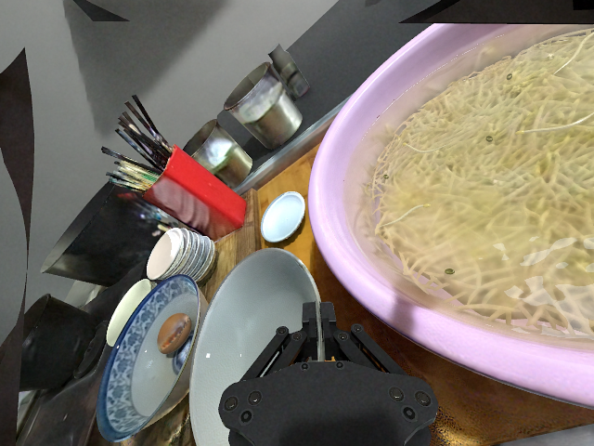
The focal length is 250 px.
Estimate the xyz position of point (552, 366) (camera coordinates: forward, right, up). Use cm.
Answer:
(9.9, 10.3, -5.8)

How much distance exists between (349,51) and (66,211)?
1505mm

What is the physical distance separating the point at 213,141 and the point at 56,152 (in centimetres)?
104.2

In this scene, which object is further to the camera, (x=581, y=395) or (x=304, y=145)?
(x=304, y=145)

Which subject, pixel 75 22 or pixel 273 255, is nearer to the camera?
pixel 273 255

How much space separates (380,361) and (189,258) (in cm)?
37.3

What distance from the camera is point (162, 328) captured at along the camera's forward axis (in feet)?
1.20

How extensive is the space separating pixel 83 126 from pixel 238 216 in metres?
1.00

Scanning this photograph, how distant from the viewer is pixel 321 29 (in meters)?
0.82

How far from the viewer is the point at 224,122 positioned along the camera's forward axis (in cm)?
93.9

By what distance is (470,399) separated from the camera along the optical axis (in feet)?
0.62

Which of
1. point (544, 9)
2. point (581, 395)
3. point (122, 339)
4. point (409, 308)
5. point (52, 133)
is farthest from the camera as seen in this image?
point (52, 133)

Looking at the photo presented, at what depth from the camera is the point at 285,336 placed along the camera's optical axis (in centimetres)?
13.8

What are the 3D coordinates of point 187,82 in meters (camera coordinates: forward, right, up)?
(0.968, -0.428, 0.552)

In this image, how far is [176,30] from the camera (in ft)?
2.81

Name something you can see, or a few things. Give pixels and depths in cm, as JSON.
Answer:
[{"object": "red chopstick holder", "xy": [214, 201], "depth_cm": 44.3}, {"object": "metal can", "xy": [263, 118], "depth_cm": 49.3}, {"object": "small grey container", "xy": [280, 56], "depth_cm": 55.7}, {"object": "small white saucer", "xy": [282, 220], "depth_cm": 43.3}]

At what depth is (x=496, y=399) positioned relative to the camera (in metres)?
0.18

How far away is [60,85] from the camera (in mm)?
906
